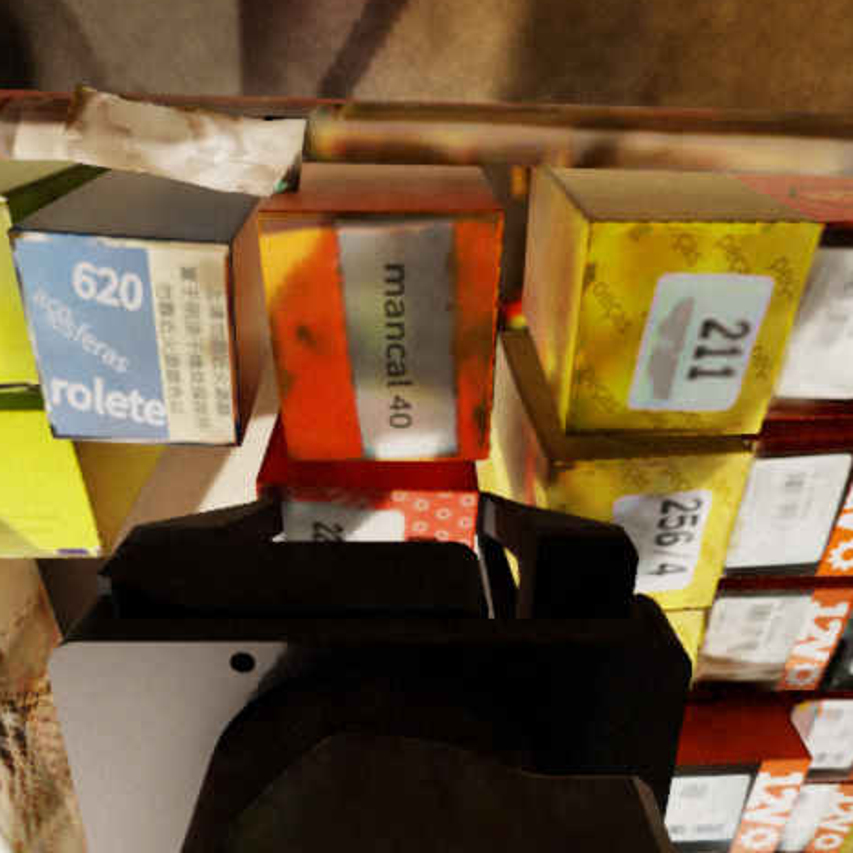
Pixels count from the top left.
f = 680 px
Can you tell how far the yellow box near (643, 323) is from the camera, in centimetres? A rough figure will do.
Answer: 16 centimetres.
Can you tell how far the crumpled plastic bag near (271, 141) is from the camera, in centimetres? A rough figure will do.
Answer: 15 centimetres.
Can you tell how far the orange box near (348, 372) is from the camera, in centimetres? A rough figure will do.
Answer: 16 centimetres.
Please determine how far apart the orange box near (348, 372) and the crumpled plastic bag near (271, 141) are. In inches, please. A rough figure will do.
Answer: 2 inches.
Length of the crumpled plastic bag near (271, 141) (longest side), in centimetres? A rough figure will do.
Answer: 6 centimetres.
